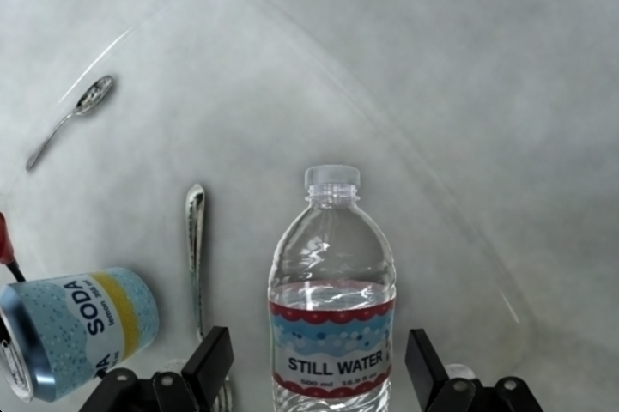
Prompt: up or down, end-effector frame, gripper line to the fork at 197,212, how far
Roughly is fine. Tell me briefly.
Response: About 5 centimeters up.

Prompt: Distance from the end of the fingers to the metal utensil at 102,87, please. Roughly is fine. Tell me briefly.
Response: 28 centimeters in a straight line.

Prompt: Q: in the gripper's own frame, how should the end effector translate to align with the point at 152,263? Roughly is fine. Answer in a sentence.
Response: Move the gripper 13 centimeters left and 1 centimeter up.

Prompt: Should the jaws be shifted right to match up with the fork at 197,212? Write 1 for yes and 0 for no.
Response: 0

